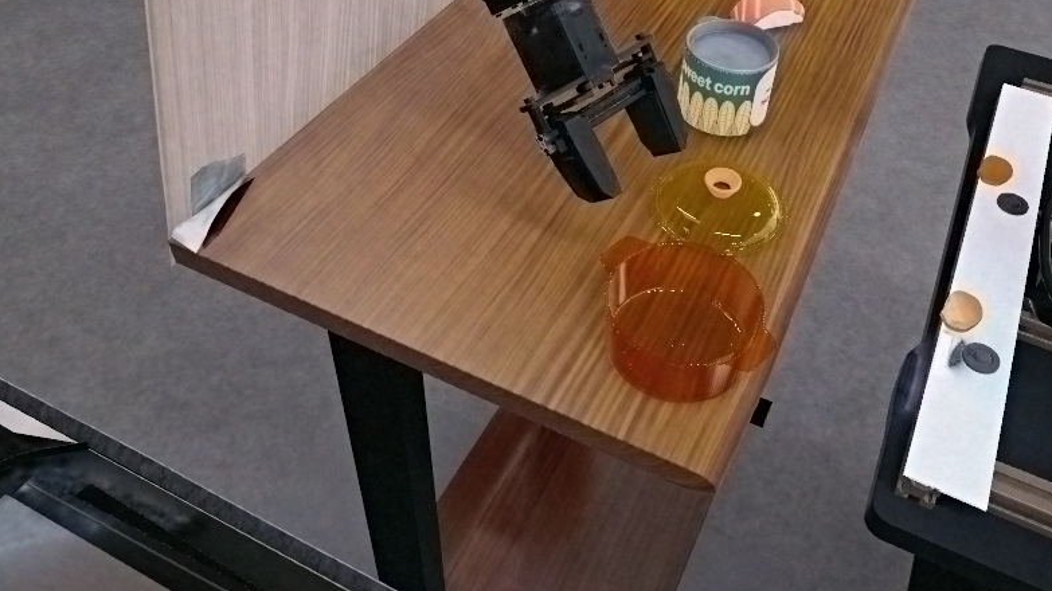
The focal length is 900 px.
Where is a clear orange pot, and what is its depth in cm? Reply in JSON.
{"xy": [696, 290], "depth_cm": 52.0}
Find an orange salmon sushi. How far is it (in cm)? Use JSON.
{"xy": [778, 4], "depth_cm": 73.3}
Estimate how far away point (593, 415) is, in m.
0.459
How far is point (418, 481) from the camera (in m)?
0.714
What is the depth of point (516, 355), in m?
0.485
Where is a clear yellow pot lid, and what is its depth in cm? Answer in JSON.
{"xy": [685, 196], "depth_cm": 56.3}
